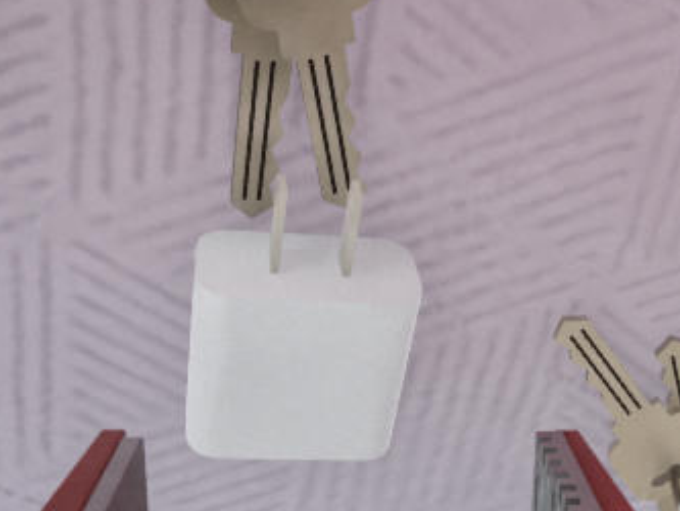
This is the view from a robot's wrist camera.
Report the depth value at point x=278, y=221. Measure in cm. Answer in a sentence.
I'd say 16.9 centimetres.
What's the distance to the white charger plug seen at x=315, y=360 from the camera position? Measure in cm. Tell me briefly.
Roughly 17.6 centimetres.
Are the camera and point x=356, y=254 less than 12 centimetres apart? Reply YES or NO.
NO
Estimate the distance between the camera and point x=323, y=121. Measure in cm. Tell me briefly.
Close to 17.1 centimetres.
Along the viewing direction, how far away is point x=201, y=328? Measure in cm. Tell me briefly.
17.2 centimetres, roughly.
